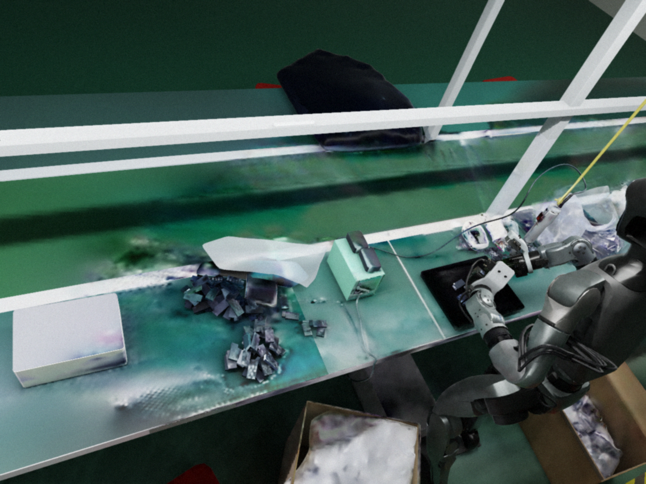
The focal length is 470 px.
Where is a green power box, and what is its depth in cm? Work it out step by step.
Position in the image: (348, 282)
Edges: (341, 238), (369, 295)
Apparent size = √((369 - 341)² + (295 - 238)²) = 64 px
Physical size ≈ 16.4 cm
Depth = focal length × physical size / apparent size = 470 × 16.4 / 64 = 120.4 cm
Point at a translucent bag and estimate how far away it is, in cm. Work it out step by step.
Position in the image: (292, 269)
Edges: (209, 256), (318, 268)
Apparent size = √((318 - 209)² + (268 - 256)²) = 110 px
Physical size ≈ 27.1 cm
Depth = focal length × physical size / apparent size = 470 × 27.1 / 110 = 115.8 cm
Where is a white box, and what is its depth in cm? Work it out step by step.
Position in the image: (47, 334)
Edges: (59, 302), (72, 376)
Apparent size = √((72 - 59)² + (376 - 302)²) = 75 px
Physical size ≈ 15.2 cm
Depth = focal length × physical size / apparent size = 470 × 15.2 / 75 = 95.3 cm
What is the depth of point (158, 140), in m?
0.82
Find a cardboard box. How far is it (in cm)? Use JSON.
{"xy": [293, 443], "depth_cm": 141.8}
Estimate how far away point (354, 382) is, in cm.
182.8
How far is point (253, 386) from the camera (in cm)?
101.4
